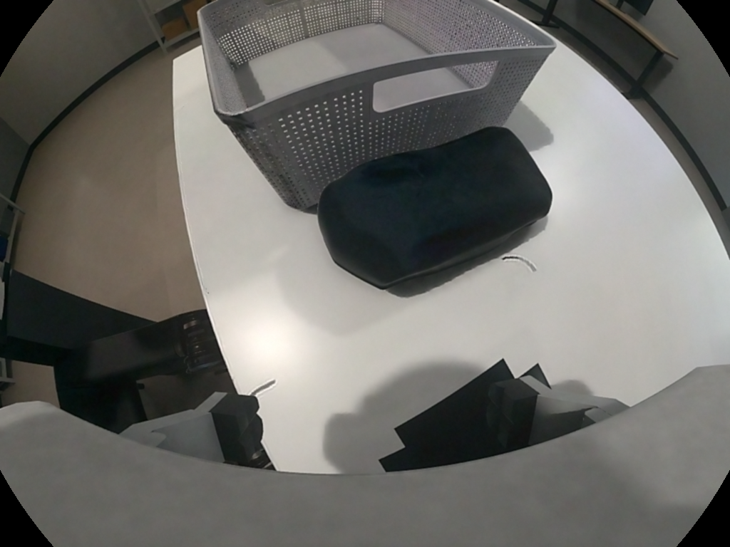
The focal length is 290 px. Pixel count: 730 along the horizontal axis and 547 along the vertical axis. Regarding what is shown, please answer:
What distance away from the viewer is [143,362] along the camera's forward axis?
391mm

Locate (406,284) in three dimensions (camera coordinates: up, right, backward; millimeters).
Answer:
(-9, 33, -223)

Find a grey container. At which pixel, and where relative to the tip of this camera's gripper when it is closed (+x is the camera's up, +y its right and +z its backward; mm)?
(351, 76), offset (155, -11, -46)

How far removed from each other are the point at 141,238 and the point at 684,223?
1.82 metres

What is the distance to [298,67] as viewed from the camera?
1.026ft

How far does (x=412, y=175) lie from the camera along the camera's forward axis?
18.9 centimetres

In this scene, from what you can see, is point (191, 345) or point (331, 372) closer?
point (331, 372)

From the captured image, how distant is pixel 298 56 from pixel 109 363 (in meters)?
0.63

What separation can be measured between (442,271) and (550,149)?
224mm

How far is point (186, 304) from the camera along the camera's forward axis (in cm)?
99.3

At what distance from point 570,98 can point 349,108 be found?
0.41 metres

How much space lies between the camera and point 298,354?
207mm

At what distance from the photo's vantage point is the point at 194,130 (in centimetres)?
29.0

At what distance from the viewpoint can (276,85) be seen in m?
0.30

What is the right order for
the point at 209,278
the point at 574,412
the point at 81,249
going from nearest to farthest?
the point at 574,412 < the point at 209,278 < the point at 81,249

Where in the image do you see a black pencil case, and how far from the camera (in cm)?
(380, 229), 17.3 cm

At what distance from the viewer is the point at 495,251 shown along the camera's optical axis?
23.1 centimetres

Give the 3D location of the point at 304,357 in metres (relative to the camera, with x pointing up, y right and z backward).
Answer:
(-0.064, -0.046, -0.206)

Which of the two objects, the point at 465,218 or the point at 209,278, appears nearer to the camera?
the point at 465,218
